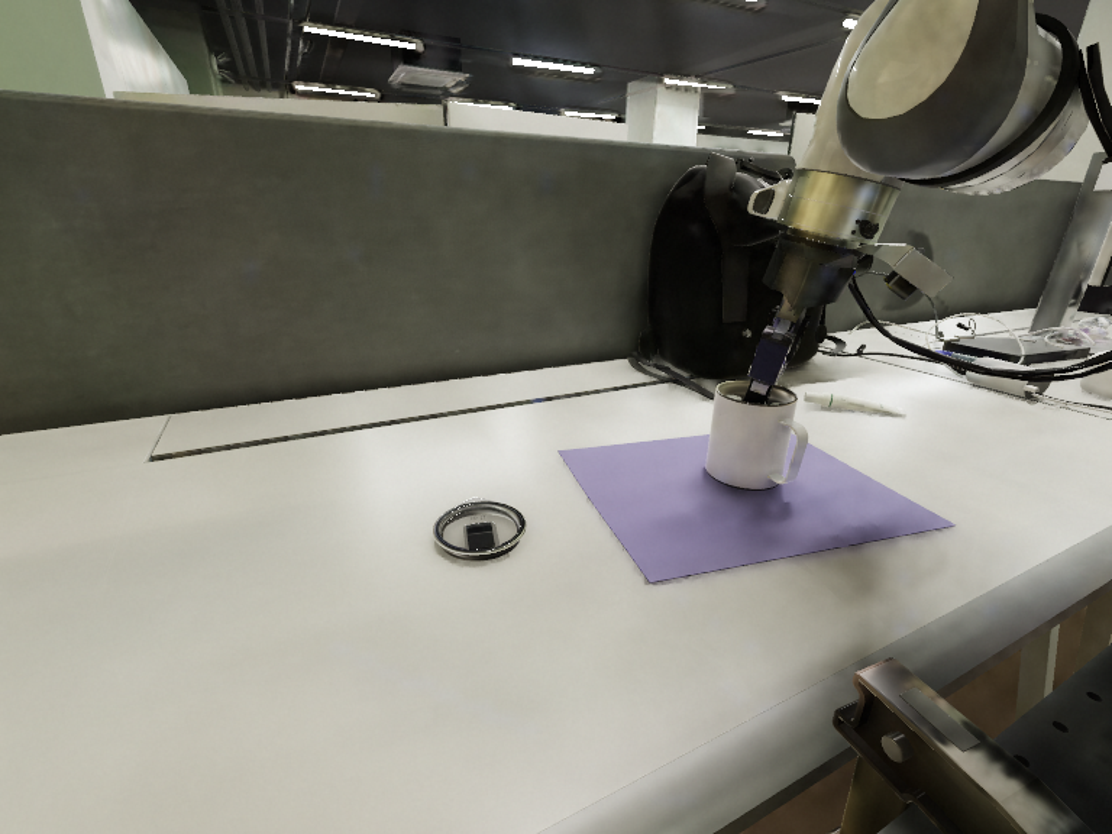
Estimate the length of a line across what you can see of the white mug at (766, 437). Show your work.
True size ~ 9.9 cm
Endpoints: (711, 430), (807, 443)
Size in pixels = sqrt((807 - 711)**2 + (443 - 430)**2) = 97 px
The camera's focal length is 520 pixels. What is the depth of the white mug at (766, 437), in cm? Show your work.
Distance from the camera = focal length * true size / size in pixels = 520 * 9.9 / 97 = 53.1 cm
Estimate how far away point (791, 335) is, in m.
0.468
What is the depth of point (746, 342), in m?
0.912
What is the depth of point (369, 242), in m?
0.812
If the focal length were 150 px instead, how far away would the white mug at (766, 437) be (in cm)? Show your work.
Distance from the camera = focal length * true size / size in pixels = 150 * 9.9 / 97 = 15.3 cm
